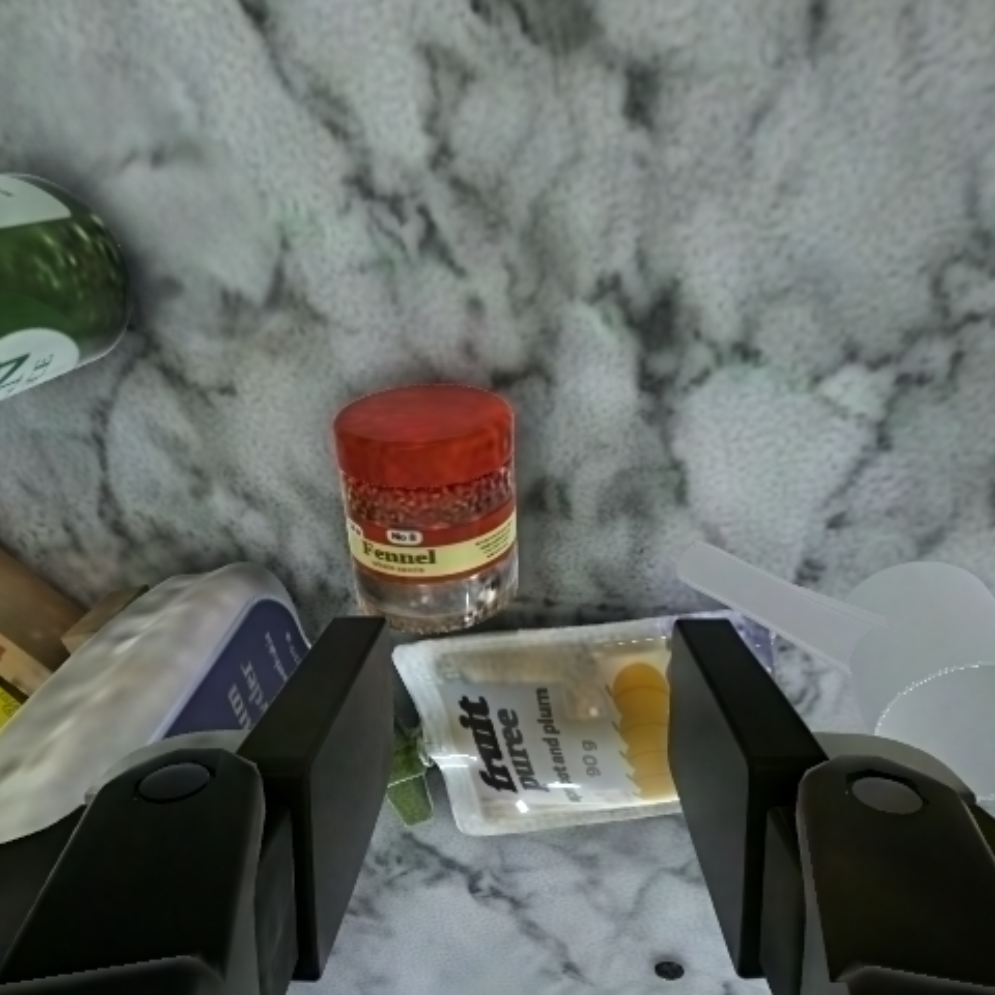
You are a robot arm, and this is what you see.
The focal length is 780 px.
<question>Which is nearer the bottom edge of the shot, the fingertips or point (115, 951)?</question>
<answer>Point (115, 951)</answer>
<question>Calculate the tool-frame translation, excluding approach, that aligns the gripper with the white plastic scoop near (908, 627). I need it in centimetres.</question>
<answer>9.2 centimetres right; 2.4 centimetres down</answer>
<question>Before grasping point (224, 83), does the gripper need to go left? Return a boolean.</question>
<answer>True</answer>
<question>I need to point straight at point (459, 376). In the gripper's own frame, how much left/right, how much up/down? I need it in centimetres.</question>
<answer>2.0 centimetres left; 3.5 centimetres up</answer>
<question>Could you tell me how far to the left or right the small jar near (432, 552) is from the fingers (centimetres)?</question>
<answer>2.4 centimetres left</answer>
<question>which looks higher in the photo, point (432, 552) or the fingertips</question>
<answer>Point (432, 552)</answer>
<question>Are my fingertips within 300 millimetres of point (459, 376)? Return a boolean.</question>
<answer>True</answer>
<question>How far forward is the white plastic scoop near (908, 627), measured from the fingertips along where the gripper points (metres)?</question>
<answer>0.085 metres</answer>
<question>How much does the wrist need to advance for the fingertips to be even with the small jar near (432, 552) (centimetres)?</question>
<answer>7.9 centimetres</answer>
